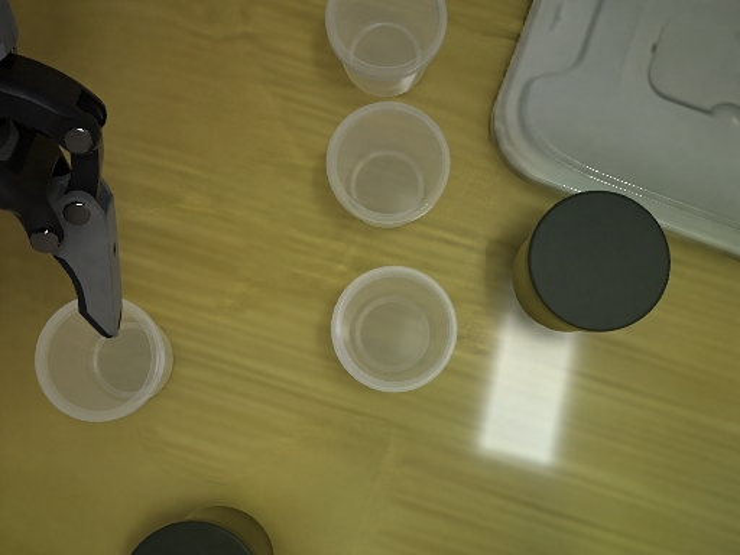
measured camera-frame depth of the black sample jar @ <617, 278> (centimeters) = 40.9
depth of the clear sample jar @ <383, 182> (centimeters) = 43.2
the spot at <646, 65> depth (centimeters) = 48.1
